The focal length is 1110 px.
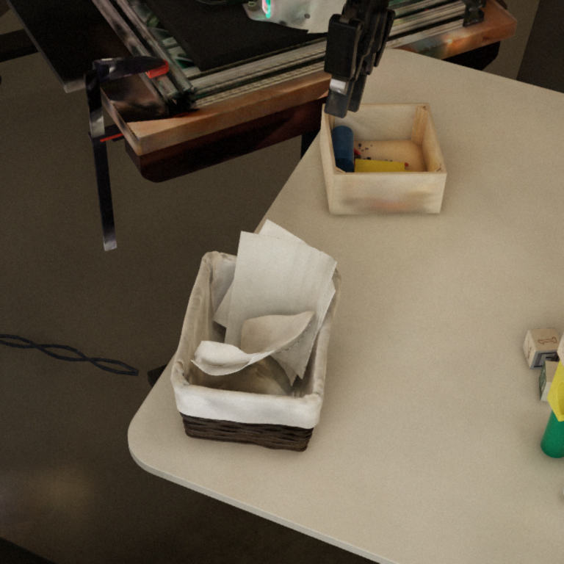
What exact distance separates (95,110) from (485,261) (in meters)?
0.546

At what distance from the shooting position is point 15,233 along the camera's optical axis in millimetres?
2284

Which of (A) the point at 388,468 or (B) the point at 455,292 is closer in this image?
(A) the point at 388,468

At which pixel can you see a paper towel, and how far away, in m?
(269,334), 1.085 m

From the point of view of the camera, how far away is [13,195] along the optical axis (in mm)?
2363

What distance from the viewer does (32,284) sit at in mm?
2190

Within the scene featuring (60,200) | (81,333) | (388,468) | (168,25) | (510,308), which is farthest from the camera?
(60,200)

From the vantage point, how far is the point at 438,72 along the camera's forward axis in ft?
4.960

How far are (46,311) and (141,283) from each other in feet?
0.634

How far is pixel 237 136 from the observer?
151.8 cm

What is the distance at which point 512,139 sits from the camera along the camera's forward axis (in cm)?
141.8

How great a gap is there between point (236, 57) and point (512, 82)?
37.5cm

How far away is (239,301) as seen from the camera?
3.713 ft

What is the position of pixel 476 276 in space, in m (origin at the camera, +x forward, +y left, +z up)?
(1.245, -0.218, 0.006)

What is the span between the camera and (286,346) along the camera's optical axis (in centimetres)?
109.1

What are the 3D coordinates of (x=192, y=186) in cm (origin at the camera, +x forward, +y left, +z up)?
(241.2, 19.6, 20.9)

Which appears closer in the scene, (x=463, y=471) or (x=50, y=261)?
(x=463, y=471)

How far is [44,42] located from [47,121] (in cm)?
103.2
